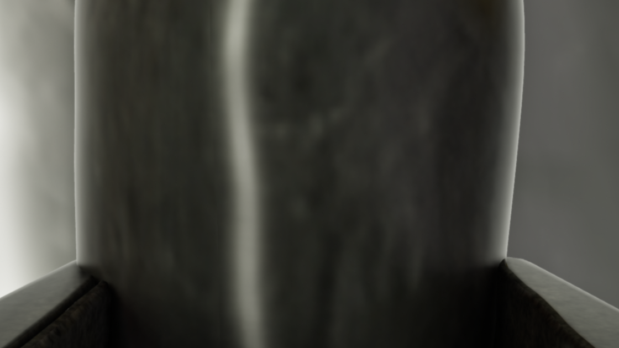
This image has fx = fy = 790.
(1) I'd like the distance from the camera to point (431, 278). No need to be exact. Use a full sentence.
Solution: From the viewpoint of this photo, point (431, 278) is 6 cm away.
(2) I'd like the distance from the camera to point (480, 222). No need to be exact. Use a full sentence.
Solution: From the viewpoint of this photo, point (480, 222) is 6 cm away.
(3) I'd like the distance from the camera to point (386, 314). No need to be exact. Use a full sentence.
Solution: From the viewpoint of this photo, point (386, 314) is 6 cm away.
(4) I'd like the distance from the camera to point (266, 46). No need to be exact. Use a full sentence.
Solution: From the viewpoint of this photo, point (266, 46) is 5 cm away.
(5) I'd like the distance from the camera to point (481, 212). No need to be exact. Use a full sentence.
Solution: From the viewpoint of this photo, point (481, 212) is 6 cm away.
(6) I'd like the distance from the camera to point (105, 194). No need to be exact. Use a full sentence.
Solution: From the viewpoint of this photo, point (105, 194) is 6 cm away.
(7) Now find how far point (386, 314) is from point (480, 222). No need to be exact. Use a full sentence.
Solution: The straight-line distance between point (480, 222) and point (386, 314) is 1 cm.
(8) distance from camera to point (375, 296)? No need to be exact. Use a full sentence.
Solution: Relative to the camera, point (375, 296) sits at a depth of 6 cm.
